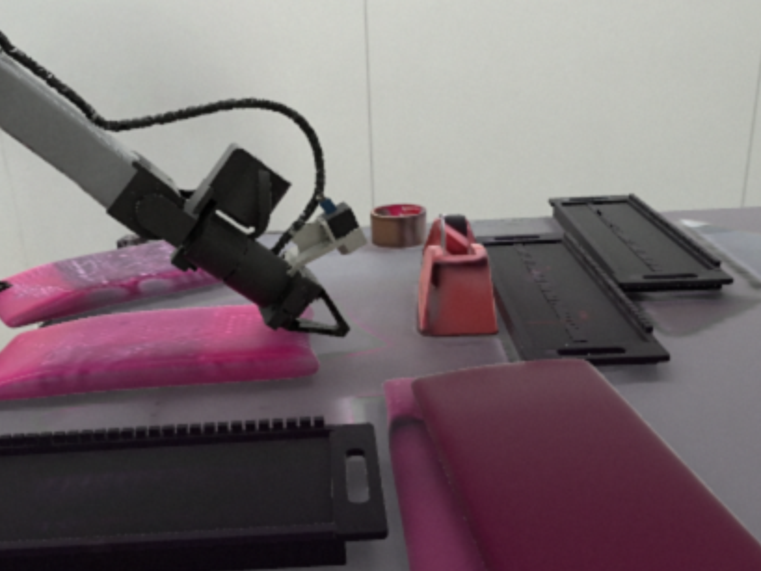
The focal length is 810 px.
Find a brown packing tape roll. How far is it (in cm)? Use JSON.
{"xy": [402, 229], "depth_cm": 126.1}
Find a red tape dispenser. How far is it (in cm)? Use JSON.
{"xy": [460, 294], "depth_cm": 91.4}
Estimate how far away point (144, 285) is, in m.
1.10
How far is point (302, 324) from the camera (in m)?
0.88
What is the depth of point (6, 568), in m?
0.56
